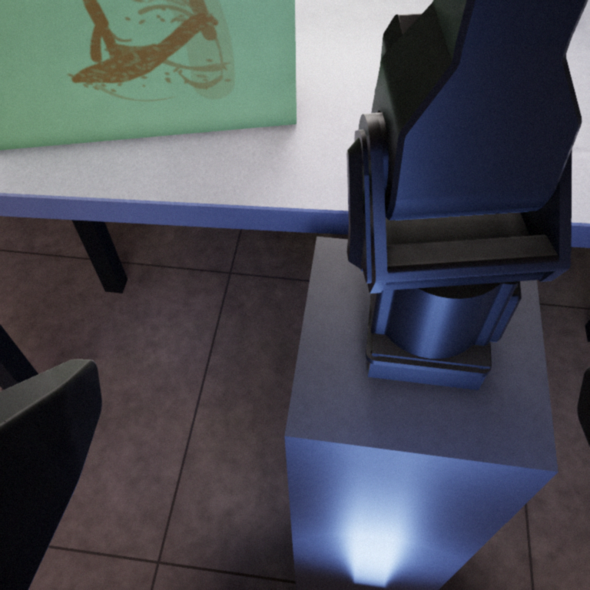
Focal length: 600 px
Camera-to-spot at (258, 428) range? ~43.8 in
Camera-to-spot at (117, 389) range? ~45.8 in
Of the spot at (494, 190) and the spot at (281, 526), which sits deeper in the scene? The spot at (281, 526)
